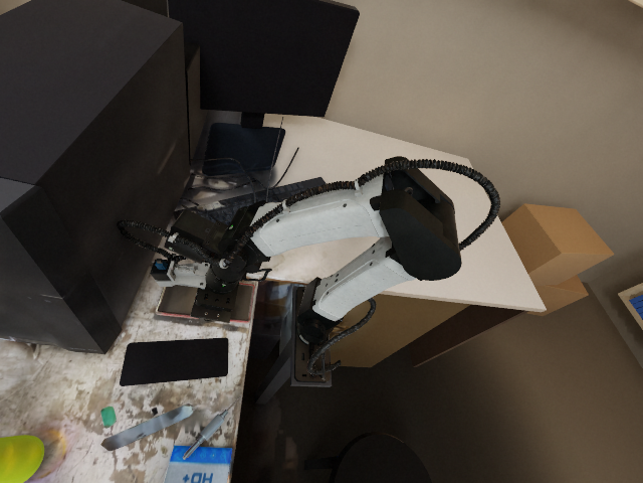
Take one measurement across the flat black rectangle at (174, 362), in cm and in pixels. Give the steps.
Real size ≈ 7.1 cm
Endpoints: (173, 340), (175, 381)
Size in pixels = √((175 - 173)² + (381 - 340)²) = 41 px
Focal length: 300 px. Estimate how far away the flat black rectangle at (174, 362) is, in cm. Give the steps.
Depth = focal length · real size / size in pixels = 300 · 7.1 / 41 = 52.0 cm
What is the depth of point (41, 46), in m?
0.368
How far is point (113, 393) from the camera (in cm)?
48.6
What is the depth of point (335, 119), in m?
1.192
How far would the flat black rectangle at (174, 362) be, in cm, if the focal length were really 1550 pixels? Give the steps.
Depth = focal length · real size / size in pixels = 1550 · 7.1 / 41 = 268.4 cm
